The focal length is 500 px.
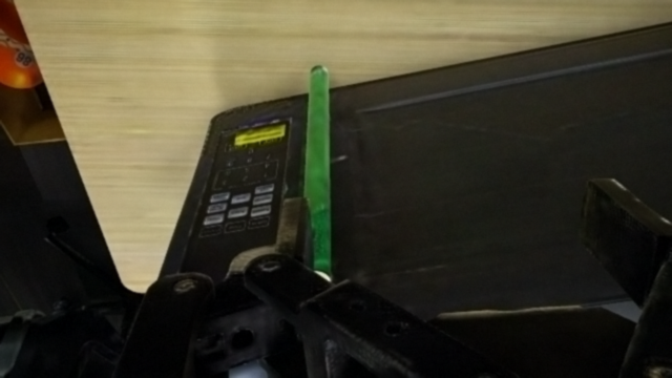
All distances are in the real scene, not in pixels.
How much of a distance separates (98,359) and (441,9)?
1.512 metres

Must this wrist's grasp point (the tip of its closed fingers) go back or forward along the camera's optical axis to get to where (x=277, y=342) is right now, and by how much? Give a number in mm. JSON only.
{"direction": "back", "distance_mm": 56}

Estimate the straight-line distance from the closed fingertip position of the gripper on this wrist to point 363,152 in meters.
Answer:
0.172

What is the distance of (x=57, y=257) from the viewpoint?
1.796 metres

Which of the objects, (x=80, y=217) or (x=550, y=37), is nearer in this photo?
(x=550, y=37)

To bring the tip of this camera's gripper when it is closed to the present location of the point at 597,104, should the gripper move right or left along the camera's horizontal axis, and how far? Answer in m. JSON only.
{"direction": "right", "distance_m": 0.136}

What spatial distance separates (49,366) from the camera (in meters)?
1.521

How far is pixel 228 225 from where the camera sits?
1.017 ft

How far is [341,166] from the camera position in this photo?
1.087 ft

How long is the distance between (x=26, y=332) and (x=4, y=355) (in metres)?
0.087

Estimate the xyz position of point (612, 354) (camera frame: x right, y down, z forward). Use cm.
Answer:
(4.6, 2.8, 8.4)

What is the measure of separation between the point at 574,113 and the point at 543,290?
0.148 meters

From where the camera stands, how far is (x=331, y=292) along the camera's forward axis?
0.095 metres

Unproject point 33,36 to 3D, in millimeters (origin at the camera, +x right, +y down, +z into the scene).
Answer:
(-240, -121, 397)

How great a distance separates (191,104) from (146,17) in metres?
0.080

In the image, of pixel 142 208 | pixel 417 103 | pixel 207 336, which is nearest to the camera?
pixel 207 336

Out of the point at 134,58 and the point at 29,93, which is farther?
the point at 29,93

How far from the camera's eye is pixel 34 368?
1523mm

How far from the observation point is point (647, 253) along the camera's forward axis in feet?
0.406

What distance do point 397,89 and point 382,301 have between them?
1.047 ft

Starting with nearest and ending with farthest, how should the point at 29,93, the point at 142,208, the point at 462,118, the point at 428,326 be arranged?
the point at 428,326, the point at 462,118, the point at 142,208, the point at 29,93

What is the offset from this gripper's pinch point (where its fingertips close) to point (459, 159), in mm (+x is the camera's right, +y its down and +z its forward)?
(42, -22, 143)

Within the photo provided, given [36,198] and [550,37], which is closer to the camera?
[550,37]

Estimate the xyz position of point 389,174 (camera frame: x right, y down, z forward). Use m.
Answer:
(0.033, -0.009, 0.316)

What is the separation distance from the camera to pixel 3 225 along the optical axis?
5.541 ft

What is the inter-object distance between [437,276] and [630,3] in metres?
0.294

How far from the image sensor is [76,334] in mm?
1419
